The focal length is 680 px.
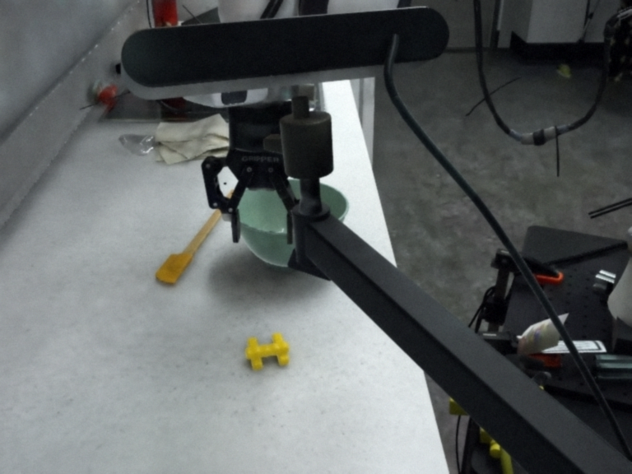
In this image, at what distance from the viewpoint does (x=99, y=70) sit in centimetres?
167.2

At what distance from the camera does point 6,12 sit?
1168 millimetres

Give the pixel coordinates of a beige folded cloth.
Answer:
[168, 137]

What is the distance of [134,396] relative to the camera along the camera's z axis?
0.746 metres

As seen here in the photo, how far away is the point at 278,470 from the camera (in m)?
0.658

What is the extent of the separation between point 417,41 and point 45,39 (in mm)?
1189

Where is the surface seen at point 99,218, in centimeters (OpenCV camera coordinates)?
(-35.0, -3.0, 110.0)

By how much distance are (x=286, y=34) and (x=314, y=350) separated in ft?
1.736

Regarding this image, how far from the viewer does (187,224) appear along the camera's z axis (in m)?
1.084

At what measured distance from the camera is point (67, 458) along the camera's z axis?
2.198ft

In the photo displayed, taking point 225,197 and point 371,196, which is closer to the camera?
point 225,197

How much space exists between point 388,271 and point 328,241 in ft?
0.139

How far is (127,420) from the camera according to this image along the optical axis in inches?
28.12

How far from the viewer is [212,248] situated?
1021mm

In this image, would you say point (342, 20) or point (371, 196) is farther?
point (371, 196)

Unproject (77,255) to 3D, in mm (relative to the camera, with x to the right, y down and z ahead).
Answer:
(-350, 27, 1001)

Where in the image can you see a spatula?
(170, 267)

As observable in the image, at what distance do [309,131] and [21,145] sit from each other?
97.7 centimetres

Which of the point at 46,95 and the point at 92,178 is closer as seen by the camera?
the point at 92,178
